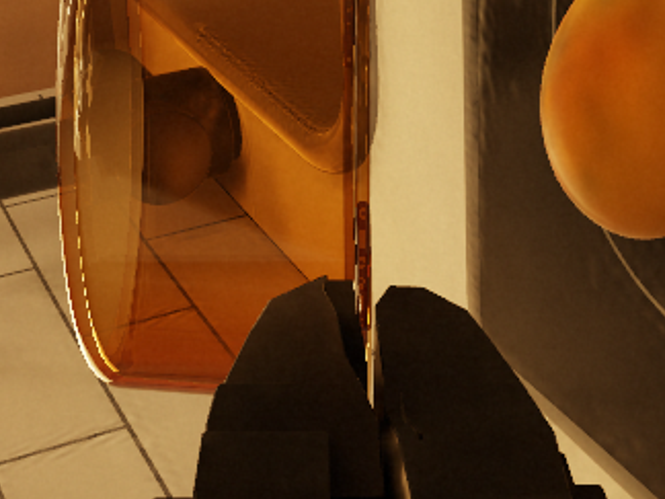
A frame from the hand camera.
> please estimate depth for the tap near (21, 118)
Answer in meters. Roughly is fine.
Around 0.49 metres
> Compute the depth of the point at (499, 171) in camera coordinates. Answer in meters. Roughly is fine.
Around 0.30 metres
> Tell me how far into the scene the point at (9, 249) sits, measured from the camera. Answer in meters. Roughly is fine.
Around 0.47 metres
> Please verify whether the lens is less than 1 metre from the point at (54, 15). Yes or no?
Yes
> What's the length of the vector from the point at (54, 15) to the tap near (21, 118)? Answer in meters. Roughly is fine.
Around 0.11 metres
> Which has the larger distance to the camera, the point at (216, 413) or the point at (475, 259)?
The point at (475, 259)
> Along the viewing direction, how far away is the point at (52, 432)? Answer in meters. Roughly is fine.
Around 0.38 metres
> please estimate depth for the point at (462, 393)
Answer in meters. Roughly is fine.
Around 0.15 metres
